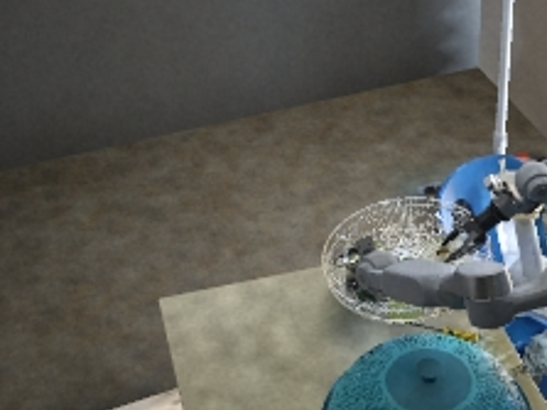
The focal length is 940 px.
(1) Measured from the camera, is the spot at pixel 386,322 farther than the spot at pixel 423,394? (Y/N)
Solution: Y
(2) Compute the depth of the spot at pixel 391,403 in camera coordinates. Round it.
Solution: The camera is 1.9 metres from the spot at pixel 391,403.
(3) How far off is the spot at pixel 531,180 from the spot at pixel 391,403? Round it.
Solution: It's about 0.6 metres.
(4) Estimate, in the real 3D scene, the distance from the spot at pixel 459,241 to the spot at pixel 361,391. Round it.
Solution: About 0.6 metres, straight-line.
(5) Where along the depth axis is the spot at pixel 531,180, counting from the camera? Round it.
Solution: Maybe 2.2 metres.
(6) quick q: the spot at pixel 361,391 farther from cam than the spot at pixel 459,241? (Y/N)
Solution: N
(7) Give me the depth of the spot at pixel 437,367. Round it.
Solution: Estimated at 1.9 metres.
